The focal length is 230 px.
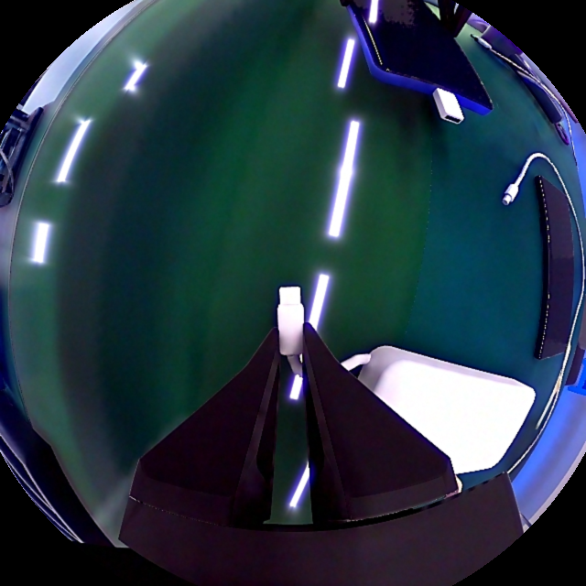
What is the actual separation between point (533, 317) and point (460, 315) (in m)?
0.096

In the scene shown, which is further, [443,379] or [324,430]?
[443,379]

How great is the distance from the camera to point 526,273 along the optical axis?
110 mm

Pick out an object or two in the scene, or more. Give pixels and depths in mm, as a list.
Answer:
- white charging cable (511, 188): 100 mm
- phone (400, 64): 58 mm

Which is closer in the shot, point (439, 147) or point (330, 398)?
point (330, 398)

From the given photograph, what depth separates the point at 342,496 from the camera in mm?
23

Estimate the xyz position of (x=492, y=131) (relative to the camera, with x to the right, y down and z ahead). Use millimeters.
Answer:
(163, -133, 103)

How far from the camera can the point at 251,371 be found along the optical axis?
0.198 ft

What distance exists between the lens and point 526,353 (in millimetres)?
115

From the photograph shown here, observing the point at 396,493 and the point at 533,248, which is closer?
the point at 396,493

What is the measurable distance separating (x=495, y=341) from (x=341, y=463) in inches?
6.29

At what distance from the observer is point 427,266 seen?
11.1 centimetres

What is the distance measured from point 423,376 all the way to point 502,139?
205 millimetres

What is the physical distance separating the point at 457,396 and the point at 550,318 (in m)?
0.140

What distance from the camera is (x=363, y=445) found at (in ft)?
0.102

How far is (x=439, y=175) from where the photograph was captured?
107 mm

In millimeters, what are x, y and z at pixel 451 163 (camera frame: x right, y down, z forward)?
(102, -83, 106)

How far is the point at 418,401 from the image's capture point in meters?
0.085
